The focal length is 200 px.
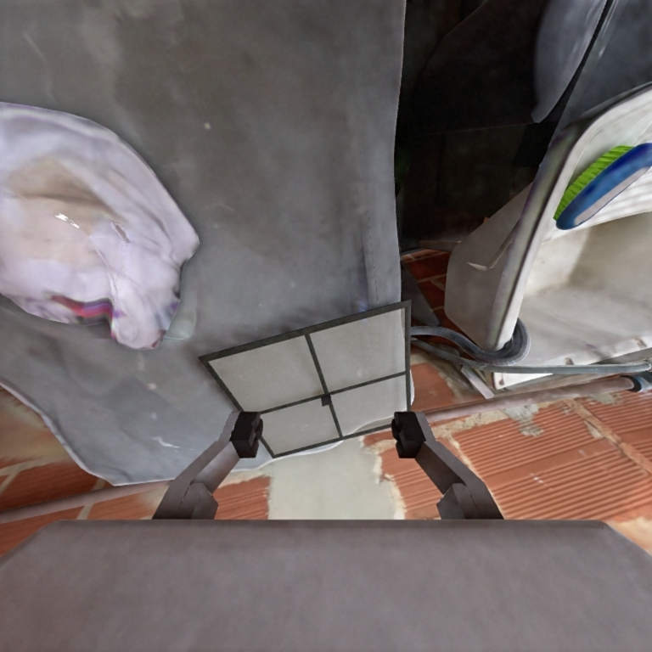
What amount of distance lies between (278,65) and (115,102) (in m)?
0.137

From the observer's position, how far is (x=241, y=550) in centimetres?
6.0

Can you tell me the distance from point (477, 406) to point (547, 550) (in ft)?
1.610

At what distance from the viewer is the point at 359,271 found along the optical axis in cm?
24.4

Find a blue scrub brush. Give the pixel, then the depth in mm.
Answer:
(595, 190), 275 mm

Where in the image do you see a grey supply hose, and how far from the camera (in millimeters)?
(536, 370), 415 millimeters

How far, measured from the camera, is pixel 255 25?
0.156 m

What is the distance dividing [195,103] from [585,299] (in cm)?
100.8

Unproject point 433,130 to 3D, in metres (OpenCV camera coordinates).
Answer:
(0.421, -0.767, 0.798)

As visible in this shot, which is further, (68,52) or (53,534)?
(68,52)

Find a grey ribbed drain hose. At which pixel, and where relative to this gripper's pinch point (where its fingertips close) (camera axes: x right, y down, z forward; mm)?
[519,345], offset (384, -12, 287)

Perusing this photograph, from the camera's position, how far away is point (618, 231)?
0.554 metres

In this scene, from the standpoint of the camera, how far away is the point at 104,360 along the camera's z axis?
0.878ft

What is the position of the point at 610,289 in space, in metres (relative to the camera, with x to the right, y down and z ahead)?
(0.837, -0.108, 0.597)

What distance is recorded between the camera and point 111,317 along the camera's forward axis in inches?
8.70

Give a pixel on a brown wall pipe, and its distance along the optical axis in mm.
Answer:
(559, 394), 446 mm

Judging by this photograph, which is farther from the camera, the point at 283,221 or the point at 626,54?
the point at 626,54

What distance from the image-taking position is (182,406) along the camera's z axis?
315mm

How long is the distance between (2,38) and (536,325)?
0.953 m

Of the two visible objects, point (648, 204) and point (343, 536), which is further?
point (648, 204)

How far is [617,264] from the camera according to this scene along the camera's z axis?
57.4 centimetres

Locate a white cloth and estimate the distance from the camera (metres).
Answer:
(76, 178), 0.162 metres
